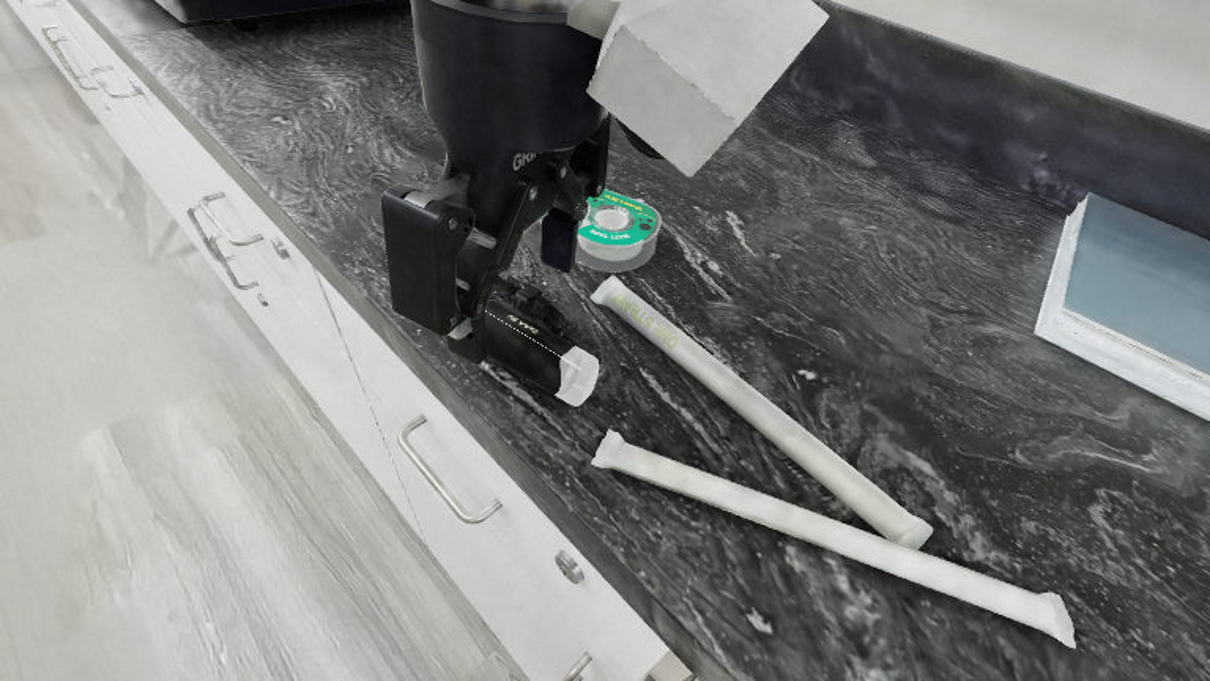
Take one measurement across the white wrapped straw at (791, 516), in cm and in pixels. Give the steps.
True size ≈ 24.1 cm
Opposite edges: (600, 443), (1072, 624)
Size in the image = sqrt((1072 - 600)^2 + (624 - 443)^2) = 506 px
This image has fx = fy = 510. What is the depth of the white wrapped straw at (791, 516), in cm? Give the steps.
Distance from the camera = focal length * true size / size in the image = 510 * 24.1 / 506 = 24.3 cm
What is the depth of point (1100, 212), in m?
0.475
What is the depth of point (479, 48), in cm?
16.6
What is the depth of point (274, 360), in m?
1.323
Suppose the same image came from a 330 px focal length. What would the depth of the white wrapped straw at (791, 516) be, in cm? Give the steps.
Distance from the camera = focal length * true size / size in the image = 330 * 24.1 / 506 = 15.7 cm
